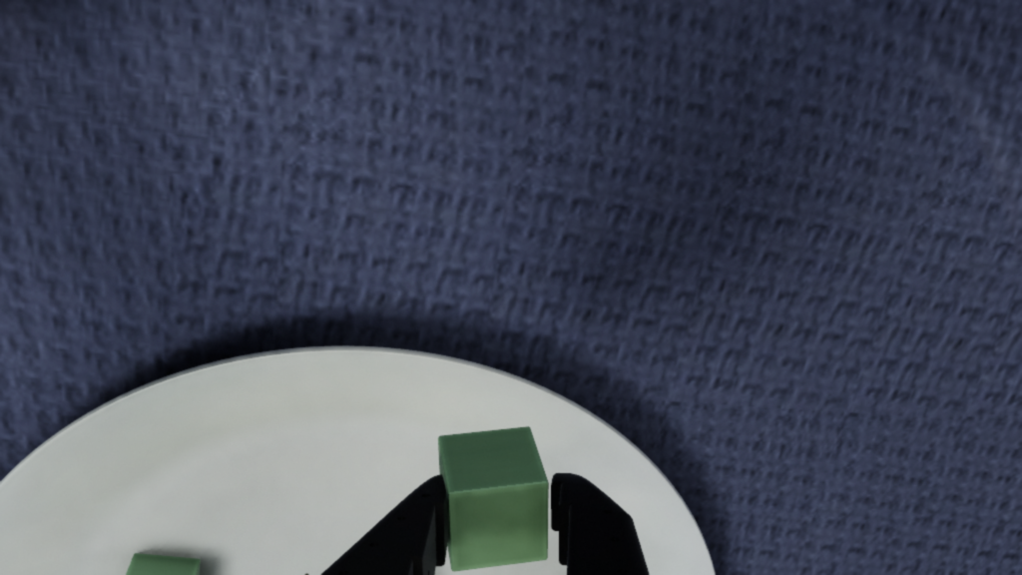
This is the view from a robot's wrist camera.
Prompt: Edge to edge, how wide is the green cube @ 490,514? Answer in a sentence.
Response: My estimate is 2.0 cm.

